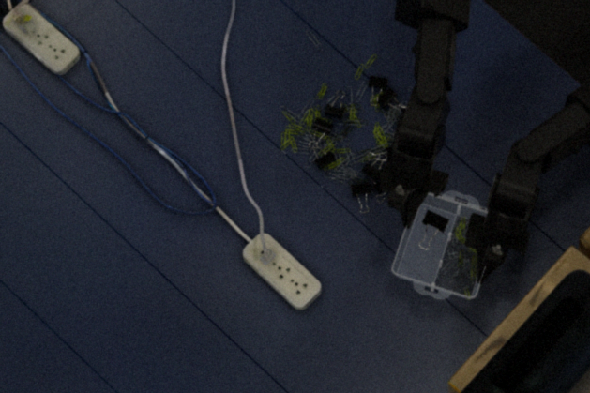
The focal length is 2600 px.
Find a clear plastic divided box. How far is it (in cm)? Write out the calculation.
Location: (446, 206)
Endpoints: (429, 295), (461, 194)
Apparent size = √((461 − 429)² + (295 − 194)²) = 106 px
True size ≈ 18.4 cm
Depth = focal length × true size ÷ apparent size = 2600 × 18.4 ÷ 106 = 451.3 cm
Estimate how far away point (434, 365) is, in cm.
431.3
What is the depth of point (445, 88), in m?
4.215
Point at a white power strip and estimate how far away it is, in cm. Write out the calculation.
Location: (296, 291)
Endpoints: (250, 241), (313, 301)
Apparent size = √((313 − 250)² + (301 − 241)²) = 87 px
True size ≈ 14.9 cm
Depth = focal length × true size ÷ apparent size = 2600 × 14.9 ÷ 87 = 445.3 cm
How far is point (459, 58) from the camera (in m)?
4.495
